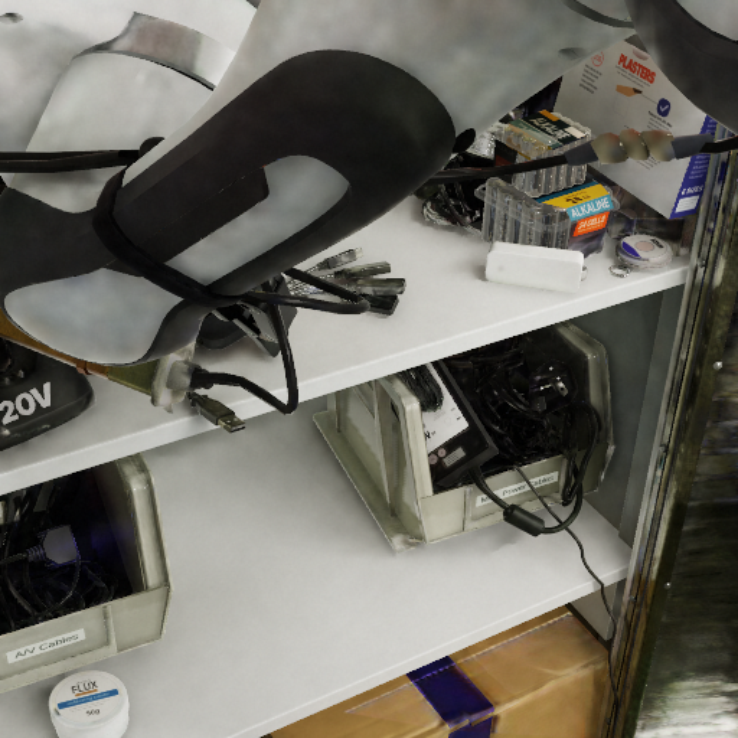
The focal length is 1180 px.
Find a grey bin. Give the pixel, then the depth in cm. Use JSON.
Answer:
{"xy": [385, 474], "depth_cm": 109.8}

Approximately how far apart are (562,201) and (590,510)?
1.268ft

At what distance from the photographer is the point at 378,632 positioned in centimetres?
101.3

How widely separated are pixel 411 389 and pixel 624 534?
26.3 centimetres

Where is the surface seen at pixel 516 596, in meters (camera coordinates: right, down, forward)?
(0.132, 0.203, 1.052)

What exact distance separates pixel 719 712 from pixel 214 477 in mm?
555

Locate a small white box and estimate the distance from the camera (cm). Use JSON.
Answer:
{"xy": [531, 274], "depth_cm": 86.5}

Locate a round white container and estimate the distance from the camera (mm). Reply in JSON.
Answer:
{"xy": [103, 692], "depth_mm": 916}

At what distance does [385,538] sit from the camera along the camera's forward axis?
1.111 m

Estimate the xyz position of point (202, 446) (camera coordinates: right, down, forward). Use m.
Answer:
(-0.172, 0.080, 1.220)

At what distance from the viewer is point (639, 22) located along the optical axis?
0.644ft

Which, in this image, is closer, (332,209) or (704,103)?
(704,103)

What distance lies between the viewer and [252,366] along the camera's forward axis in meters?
0.781

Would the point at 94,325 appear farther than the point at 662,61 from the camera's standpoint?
Yes

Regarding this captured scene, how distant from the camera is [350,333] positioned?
2.679 feet

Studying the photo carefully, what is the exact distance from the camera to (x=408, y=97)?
34.2cm

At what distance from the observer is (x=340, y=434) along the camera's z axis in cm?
122.6

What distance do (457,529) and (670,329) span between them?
0.261 m

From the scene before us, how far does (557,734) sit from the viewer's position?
3.834 ft

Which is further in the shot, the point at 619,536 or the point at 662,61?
the point at 619,536
